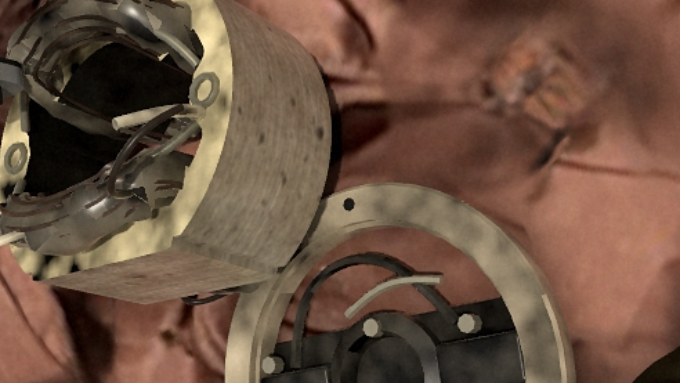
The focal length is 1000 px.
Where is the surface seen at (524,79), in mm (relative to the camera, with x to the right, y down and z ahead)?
(50, -30, 271)

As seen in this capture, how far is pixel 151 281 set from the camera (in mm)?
278

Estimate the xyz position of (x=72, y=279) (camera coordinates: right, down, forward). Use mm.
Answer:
(-73, 24, 275)

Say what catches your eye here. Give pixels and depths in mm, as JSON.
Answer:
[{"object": "round metal end bracket", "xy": [437, 358], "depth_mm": 272}, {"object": "motor stator", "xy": [220, 231], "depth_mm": 253}]

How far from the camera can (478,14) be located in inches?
11.15

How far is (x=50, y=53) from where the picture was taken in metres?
0.281

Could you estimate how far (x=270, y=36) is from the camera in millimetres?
274

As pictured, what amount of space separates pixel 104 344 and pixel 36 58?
11.3 cm

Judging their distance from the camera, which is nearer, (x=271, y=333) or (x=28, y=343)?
(x=271, y=333)

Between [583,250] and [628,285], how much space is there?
0.015 m

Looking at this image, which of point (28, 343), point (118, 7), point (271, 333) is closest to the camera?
point (118, 7)

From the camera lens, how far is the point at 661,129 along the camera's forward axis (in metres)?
0.253

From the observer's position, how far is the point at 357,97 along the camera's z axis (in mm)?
303

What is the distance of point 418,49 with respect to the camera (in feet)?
0.946

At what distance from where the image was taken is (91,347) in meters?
0.352

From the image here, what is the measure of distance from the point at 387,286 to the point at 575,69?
0.078m
